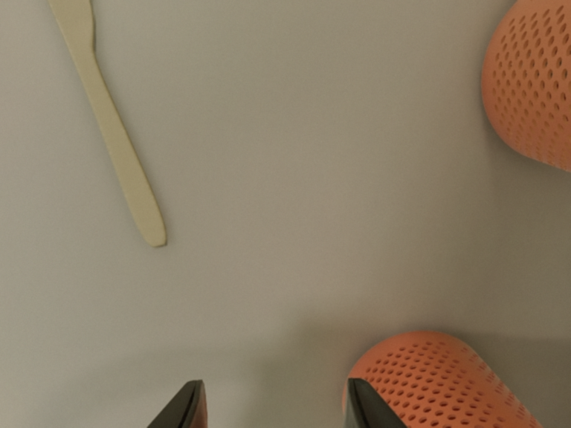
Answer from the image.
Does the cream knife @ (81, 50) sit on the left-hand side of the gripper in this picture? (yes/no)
yes
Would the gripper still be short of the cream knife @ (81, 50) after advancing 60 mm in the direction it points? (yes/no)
yes
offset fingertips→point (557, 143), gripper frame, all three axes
105 mm to the right / 32 mm up / 90 mm forward
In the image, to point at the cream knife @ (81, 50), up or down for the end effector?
up
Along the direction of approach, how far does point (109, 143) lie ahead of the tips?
about 131 mm
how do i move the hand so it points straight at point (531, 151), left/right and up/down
112 mm to the right / 21 mm up
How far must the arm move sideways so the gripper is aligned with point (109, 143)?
73 mm to the left
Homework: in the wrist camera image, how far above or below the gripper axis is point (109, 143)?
23 mm up
